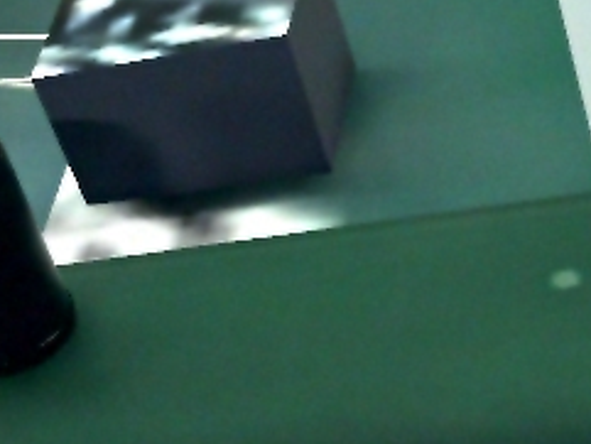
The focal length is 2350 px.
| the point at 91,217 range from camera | 1.172m |
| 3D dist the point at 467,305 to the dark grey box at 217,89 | 0.174m |
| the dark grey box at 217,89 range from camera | 1.121m |
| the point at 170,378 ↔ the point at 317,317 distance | 0.071m |
